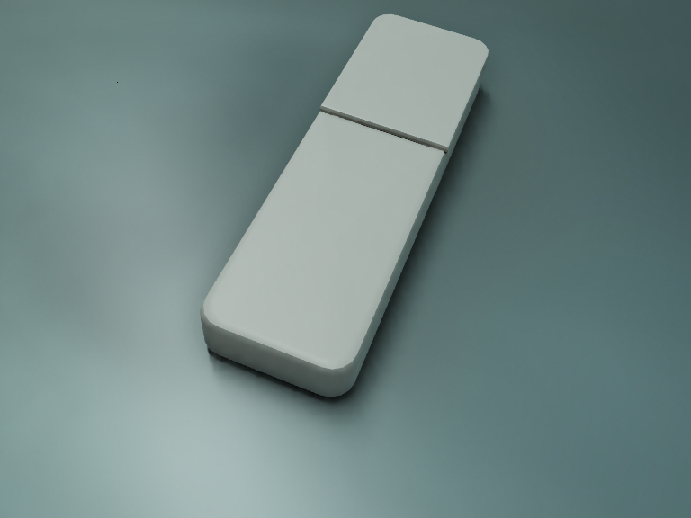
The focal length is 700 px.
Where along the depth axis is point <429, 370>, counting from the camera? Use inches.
7.7 inches.
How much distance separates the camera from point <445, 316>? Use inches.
8.1 inches.
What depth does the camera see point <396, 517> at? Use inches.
6.7 inches.
